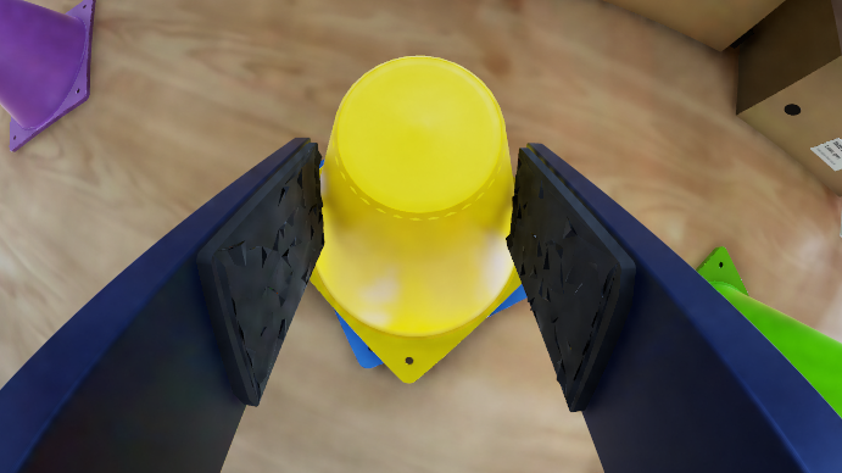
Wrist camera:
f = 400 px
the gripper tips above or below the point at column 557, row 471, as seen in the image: Above
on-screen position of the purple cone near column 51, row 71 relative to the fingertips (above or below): Above
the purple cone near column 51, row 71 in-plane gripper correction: Left 32.0 cm, up 4.8 cm
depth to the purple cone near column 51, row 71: 22.5 cm
